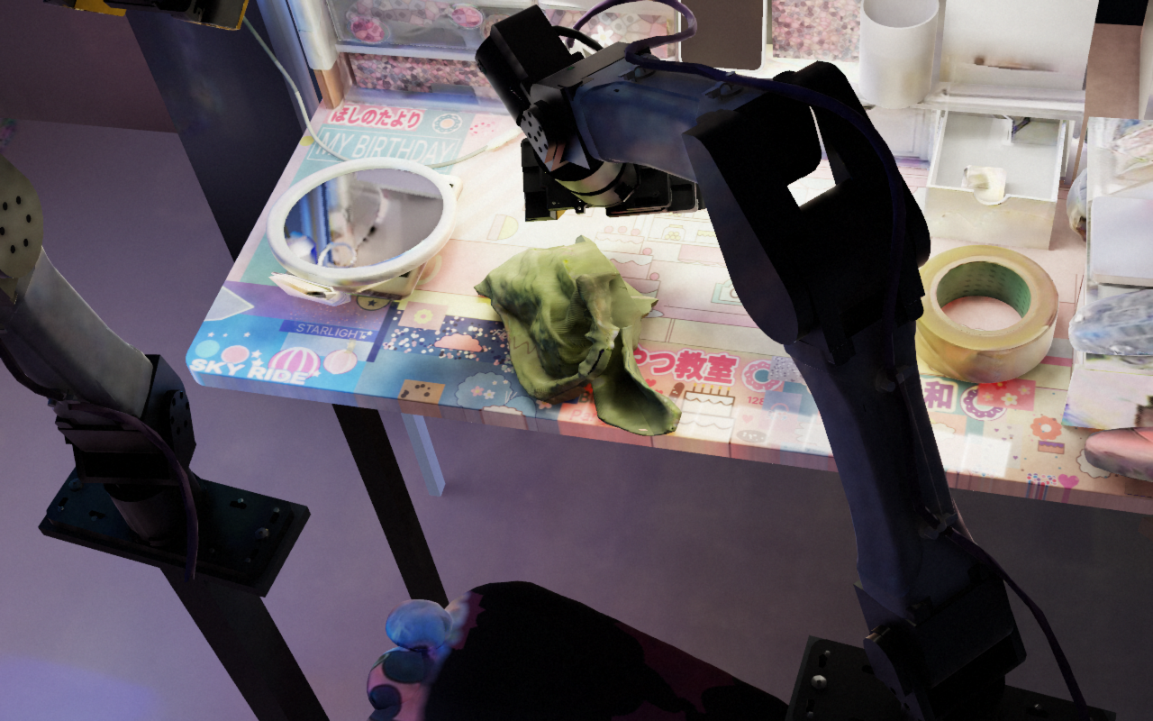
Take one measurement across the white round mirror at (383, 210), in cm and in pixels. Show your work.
Physical size: about 17.5 cm
Edges: (279, 263), (445, 179)
Size in the image = sqrt((445 - 279)^2 + (263 - 179)^2) = 186 px
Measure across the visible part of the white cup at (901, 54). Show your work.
Physical size: about 6.2 cm
Edges: (859, 53), (934, 55)
Size in the image = sqrt((934 - 859)^2 + (55 - 53)^2) = 75 px
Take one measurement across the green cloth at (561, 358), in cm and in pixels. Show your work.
Physical size: about 11.4 cm
Edges: (518, 379), (641, 320)
Size in the image = sqrt((641 - 518)^2 + (379 - 320)^2) = 136 px
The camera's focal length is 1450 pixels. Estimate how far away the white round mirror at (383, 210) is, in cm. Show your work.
Depth = focal length * physical size / size in the image = 1450 * 17.5 / 186 = 136.4 cm
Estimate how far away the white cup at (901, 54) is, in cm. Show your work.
Depth = focal length * physical size / size in the image = 1450 * 6.2 / 75 = 119.9 cm
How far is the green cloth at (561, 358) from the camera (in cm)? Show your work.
Depth = focal length * physical size / size in the image = 1450 * 11.4 / 136 = 121.5 cm
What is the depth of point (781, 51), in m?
1.31
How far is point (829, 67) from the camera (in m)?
0.77
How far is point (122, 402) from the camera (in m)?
1.03
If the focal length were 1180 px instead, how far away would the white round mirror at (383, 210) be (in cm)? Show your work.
Depth = focal length * physical size / size in the image = 1180 * 17.5 / 186 = 111.0 cm
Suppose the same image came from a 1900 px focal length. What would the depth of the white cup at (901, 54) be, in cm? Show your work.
Depth = focal length * physical size / size in the image = 1900 * 6.2 / 75 = 157.1 cm
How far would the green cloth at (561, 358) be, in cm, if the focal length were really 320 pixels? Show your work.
Depth = focal length * physical size / size in the image = 320 * 11.4 / 136 = 26.8 cm
